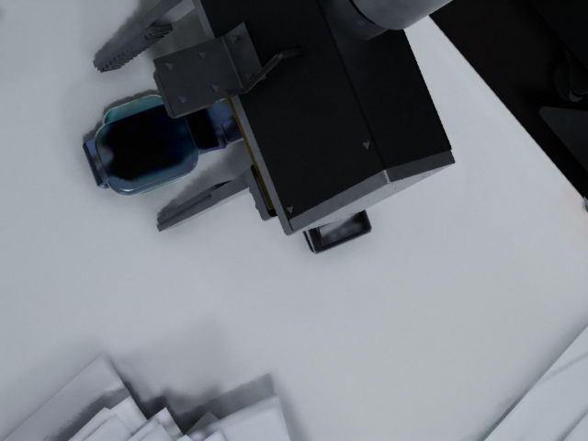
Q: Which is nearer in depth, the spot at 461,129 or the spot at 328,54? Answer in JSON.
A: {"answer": "spot at 328,54"}
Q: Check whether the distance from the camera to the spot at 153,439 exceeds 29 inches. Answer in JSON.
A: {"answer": true}
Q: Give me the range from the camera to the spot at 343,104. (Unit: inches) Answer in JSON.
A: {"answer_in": 33.2}
